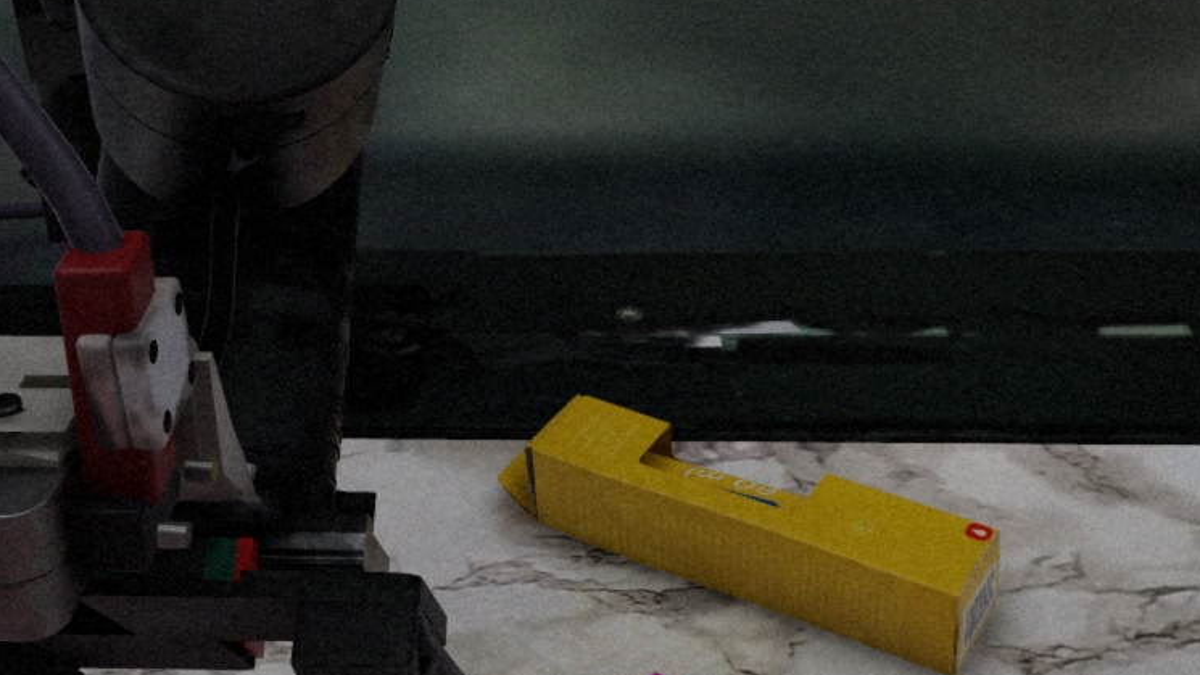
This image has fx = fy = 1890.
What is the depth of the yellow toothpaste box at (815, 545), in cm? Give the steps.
Actual size ~ 16.7 cm
Edge pixels: (531, 441), (992, 610)
Size in pixels = sqrt((992 - 531)**2 + (610 - 441)**2) = 491 px
Distance = focal length * actual size / size in pixels = 1890 * 16.7 / 491 = 64.3 cm
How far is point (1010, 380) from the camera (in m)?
0.738
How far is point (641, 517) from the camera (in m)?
0.646
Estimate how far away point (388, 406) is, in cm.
73.7
